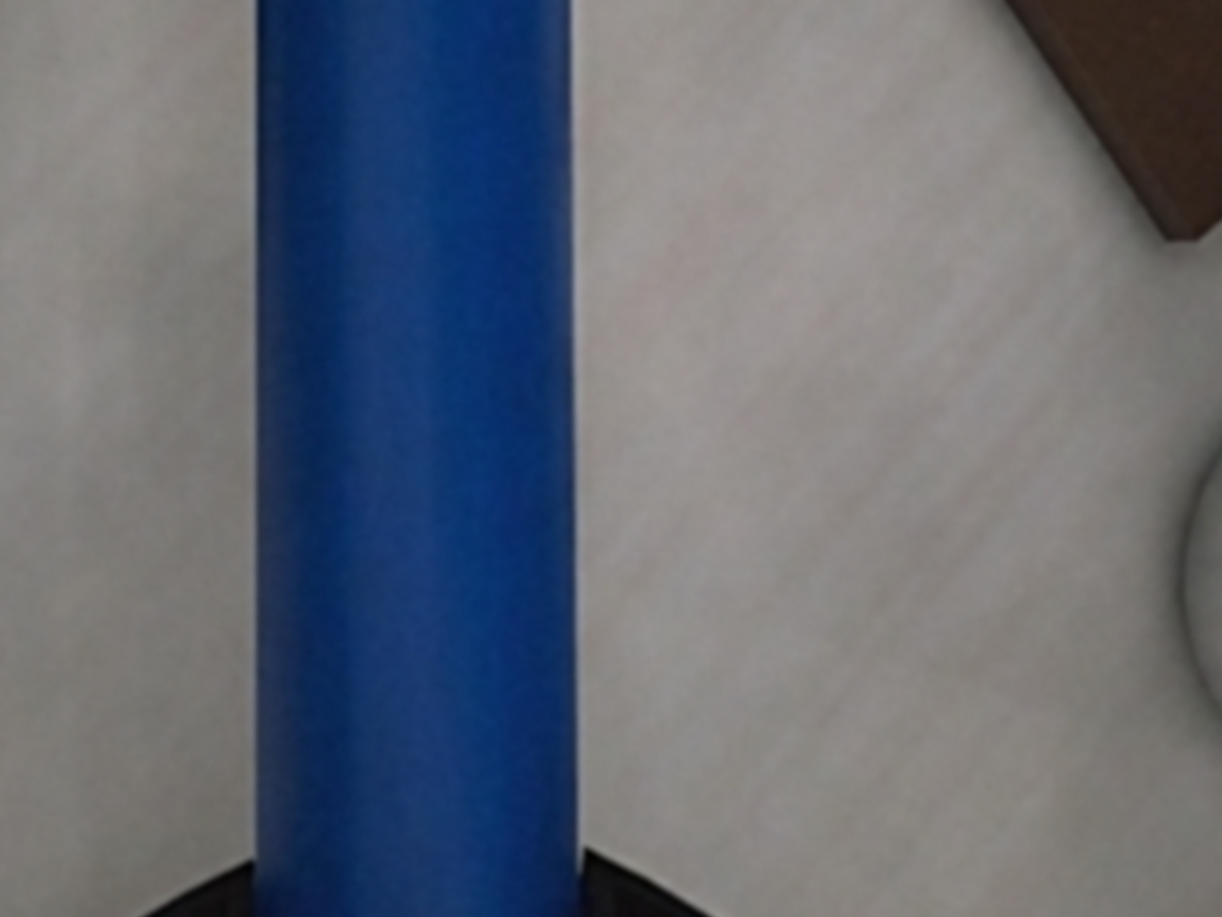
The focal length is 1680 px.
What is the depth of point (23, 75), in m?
0.191
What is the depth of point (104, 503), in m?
0.191
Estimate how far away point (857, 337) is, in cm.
20.8
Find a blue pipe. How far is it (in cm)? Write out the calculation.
Location: (380, 871)
Opposite edges: (256, 457), (575, 457)
Apparent size = 575 - 256 = 319 px
Real size ~ 2.2 cm
Depth = focal length * real size / apparent size = 1680 * 2.2 / 319 = 11.6 cm
